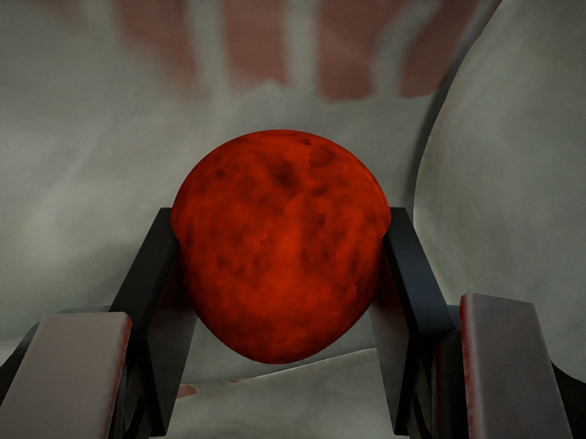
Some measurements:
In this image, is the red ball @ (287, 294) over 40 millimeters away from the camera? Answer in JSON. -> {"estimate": true}
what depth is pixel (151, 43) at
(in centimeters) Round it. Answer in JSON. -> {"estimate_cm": 14}
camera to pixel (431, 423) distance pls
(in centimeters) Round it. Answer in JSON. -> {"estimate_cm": 6}
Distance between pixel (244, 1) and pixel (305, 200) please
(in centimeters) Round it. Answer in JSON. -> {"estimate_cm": 9}
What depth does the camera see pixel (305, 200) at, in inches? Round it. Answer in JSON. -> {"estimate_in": 3}
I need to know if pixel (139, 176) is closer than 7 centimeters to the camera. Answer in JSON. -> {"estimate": false}
